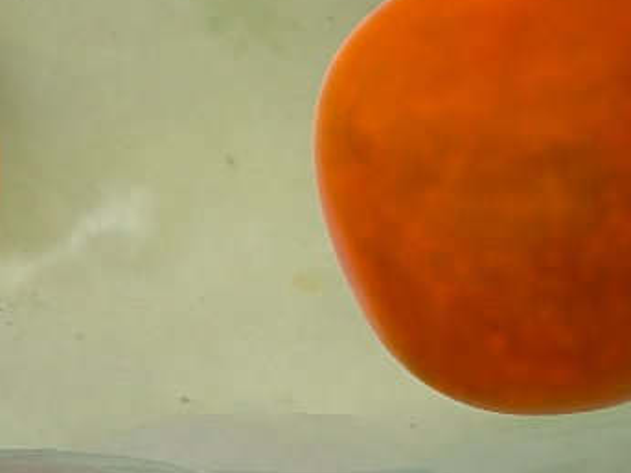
Q: what is distance between point (534, 385) and the orange round fruit at (482, 157)
(a) 0.049 m
(b) 0.033 m
A: b
Q: How much is the distance from point (545, 245) to point (381, 254)?
A: 0.023 m
Q: Can you tell how far the orange round fruit at (482, 157) is from the camera?
(a) 0.083 m
(b) 0.540 m
(c) 0.155 m
(d) 0.289 m
A: c
Q: what depth is point (492, 102) at
(a) 0.097 m
(b) 0.157 m
A: b
Q: Report the depth value at point (381, 254).
(a) 0.244 m
(b) 0.165 m
A: b
Q: Guess how far point (545, 245) is from the lens.
(a) 0.153 m
(b) 0.244 m
(c) 0.096 m
(d) 0.060 m
A: a
